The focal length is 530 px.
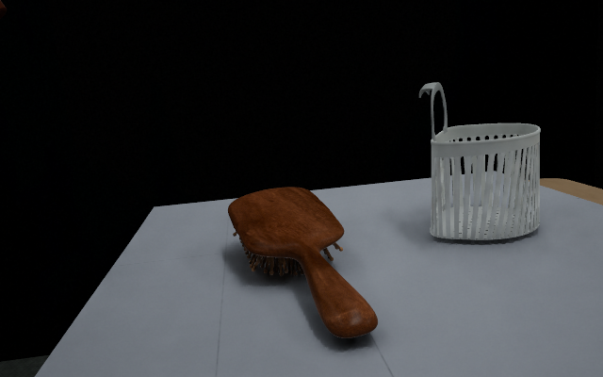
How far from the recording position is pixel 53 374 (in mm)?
306

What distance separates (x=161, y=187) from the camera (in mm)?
1624

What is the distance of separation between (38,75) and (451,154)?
1.40 meters

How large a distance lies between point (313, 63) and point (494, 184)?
1.01 m

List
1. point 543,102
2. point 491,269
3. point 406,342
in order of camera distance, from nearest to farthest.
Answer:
point 406,342, point 491,269, point 543,102

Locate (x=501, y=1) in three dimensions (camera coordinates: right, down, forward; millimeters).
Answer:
(613, -573, 1630)

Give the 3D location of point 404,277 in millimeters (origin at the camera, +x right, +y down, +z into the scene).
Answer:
(78, 68, 405)

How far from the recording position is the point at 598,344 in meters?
0.29

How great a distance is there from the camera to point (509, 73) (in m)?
1.68

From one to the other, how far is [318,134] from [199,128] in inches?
14.39

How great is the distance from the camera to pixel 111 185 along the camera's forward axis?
1589mm

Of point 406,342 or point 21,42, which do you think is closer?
point 406,342

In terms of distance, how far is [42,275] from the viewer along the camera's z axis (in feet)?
5.24

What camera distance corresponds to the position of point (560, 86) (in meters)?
1.74

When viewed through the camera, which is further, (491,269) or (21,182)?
(21,182)

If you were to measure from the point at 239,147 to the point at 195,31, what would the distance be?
13.93 inches

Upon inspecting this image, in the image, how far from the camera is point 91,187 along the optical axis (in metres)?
1.58
